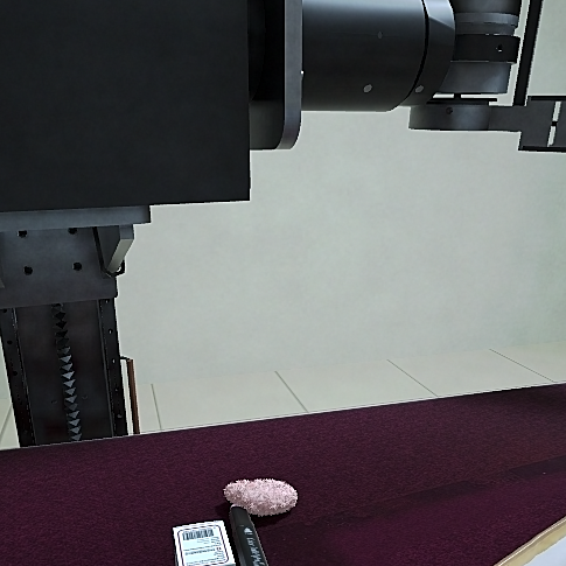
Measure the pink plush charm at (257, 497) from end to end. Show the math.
Actual size ≈ 5.6 cm
Endpoints: (226, 497), (297, 497)
Size in pixels = 297 - 226 = 71 px
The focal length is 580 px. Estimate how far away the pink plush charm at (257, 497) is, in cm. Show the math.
Distance from the camera = focal length * actual size / size in pixels = 580 * 5.6 / 71 = 45.7 cm
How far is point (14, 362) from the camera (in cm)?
71.4
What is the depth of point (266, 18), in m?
0.485
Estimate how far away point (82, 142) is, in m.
0.443
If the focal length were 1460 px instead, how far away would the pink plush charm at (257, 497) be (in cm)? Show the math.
Distance from the camera = focal length * actual size / size in pixels = 1460 * 5.6 / 71 = 115.2 cm
